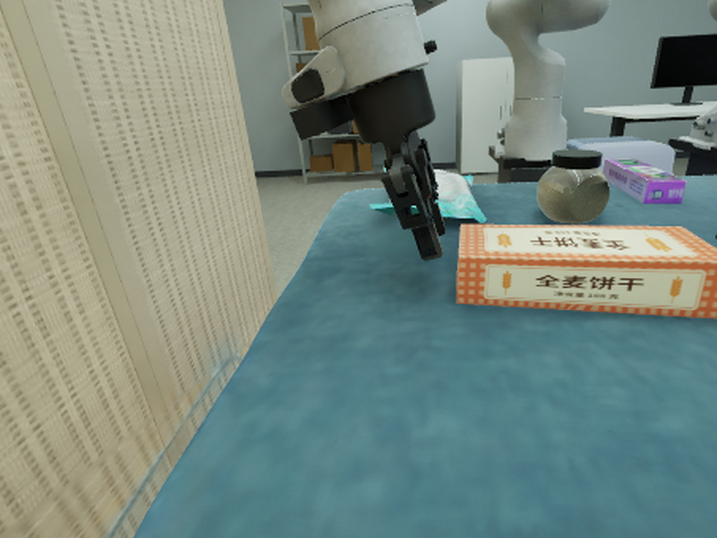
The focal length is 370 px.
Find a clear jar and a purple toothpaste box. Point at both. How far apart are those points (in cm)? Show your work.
Clear jar: at (578, 203), depth ≈ 51.4 cm
Purple toothpaste box: at (654, 181), depth ≈ 58.7 cm
Offset across the image ≈ 16.3 cm
Depth offset = 58.7 − 51.4 = 7.3 cm
Total distance = √(offset across the image² + depth offset²) = √(16.3² + 7.3²) = 17.9 cm
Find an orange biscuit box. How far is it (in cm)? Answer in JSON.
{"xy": [597, 265], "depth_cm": 31.8}
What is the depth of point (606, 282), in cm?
32.2
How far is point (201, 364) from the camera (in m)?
0.825
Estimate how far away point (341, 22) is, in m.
0.285
